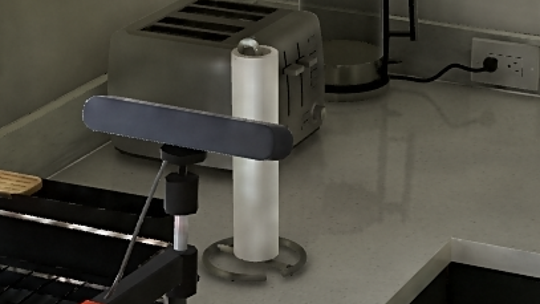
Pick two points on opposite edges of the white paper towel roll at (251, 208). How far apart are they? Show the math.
True span ≈ 5.9 cm
Edge pixels: (233, 208), (278, 208)
Span in the image = 278 - 233 = 45 px
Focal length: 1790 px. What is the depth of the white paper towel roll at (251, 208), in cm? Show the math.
Depth = focal length * true span / span in the image = 1790 * 5.9 / 45 = 234.7 cm
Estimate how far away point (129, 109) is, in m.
1.371
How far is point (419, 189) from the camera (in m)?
2.685
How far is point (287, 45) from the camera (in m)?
2.737
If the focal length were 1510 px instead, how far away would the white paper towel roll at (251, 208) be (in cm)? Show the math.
Depth = focal length * true span / span in the image = 1510 * 5.9 / 45 = 198.0 cm
